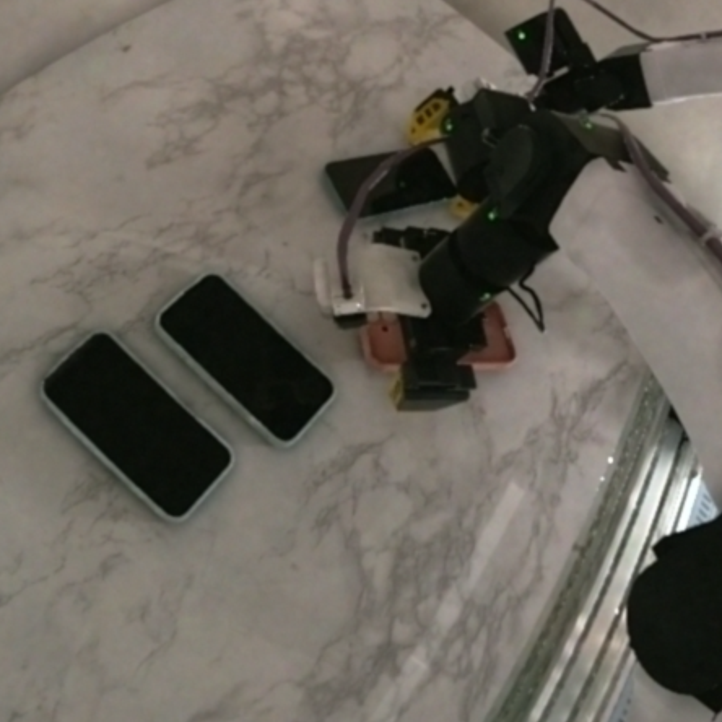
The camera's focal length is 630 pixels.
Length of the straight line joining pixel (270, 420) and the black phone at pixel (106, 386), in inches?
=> approx. 5.1 inches
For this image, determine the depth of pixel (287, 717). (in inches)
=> approx. 16.5 inches
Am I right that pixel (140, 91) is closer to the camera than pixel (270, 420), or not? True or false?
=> false
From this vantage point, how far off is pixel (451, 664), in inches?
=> approx. 18.9 inches
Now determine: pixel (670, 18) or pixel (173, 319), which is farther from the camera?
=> pixel (670, 18)
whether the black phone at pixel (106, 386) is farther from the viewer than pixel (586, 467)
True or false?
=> false
